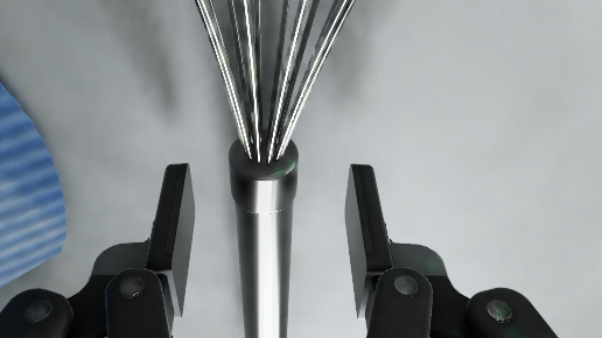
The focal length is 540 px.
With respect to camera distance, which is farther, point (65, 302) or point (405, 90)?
point (405, 90)

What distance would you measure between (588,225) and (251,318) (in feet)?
0.41

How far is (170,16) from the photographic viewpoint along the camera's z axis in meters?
0.14

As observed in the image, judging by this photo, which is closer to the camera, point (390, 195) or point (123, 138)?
point (123, 138)

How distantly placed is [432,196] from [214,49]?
10.3 cm

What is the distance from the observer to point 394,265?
0.421ft

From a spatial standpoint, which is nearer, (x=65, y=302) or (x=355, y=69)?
(x=65, y=302)

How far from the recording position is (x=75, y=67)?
0.476 feet

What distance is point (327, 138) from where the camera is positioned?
16.7 centimetres

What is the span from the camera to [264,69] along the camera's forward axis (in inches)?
5.88

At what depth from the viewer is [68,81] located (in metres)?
0.15

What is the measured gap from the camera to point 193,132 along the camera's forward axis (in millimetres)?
162

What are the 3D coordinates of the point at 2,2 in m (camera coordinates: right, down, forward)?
(-0.075, -0.042, 0.132)

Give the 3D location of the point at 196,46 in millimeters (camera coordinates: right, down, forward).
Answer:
(-28, -33, 143)

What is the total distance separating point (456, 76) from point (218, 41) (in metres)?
0.08

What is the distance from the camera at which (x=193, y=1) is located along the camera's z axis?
135 millimetres

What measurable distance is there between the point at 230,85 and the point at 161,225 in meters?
0.04
